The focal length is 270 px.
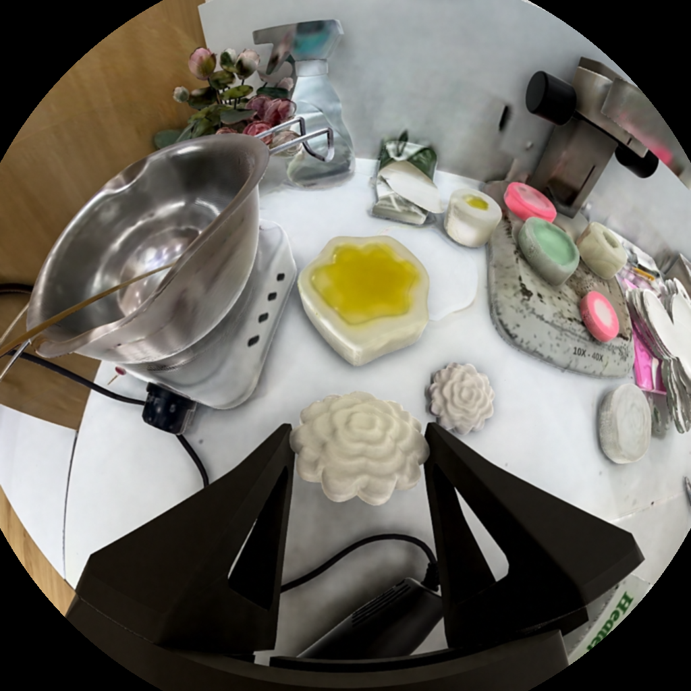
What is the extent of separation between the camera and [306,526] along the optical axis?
134 mm

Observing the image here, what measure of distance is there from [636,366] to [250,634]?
1.158ft

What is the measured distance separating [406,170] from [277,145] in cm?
13.4

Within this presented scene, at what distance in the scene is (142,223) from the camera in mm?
120

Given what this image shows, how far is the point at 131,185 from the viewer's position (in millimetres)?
103

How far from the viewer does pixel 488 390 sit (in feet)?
0.517

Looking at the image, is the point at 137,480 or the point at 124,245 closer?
the point at 124,245

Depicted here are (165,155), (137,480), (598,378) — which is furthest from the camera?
(598,378)

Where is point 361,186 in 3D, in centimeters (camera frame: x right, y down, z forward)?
(1.7, -17.5, 26.0)

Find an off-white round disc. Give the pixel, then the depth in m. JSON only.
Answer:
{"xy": [625, 428], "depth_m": 0.124}

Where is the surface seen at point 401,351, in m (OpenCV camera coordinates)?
(0.038, 0.004, 0.180)

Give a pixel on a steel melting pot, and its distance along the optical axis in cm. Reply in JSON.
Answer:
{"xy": [150, 232], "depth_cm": 12.6}

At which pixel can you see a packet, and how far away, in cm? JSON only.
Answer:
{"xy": [413, 175], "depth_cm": 23.4}

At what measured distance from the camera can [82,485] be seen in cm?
13.2

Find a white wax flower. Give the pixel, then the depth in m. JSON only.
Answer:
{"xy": [364, 441], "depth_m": 0.079}

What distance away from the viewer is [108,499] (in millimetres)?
131

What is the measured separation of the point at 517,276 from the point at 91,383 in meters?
0.338

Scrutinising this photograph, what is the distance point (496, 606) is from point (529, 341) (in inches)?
7.26

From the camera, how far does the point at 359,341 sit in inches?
5.95

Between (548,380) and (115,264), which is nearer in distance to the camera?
(115,264)

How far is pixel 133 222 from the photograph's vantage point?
0.379 feet
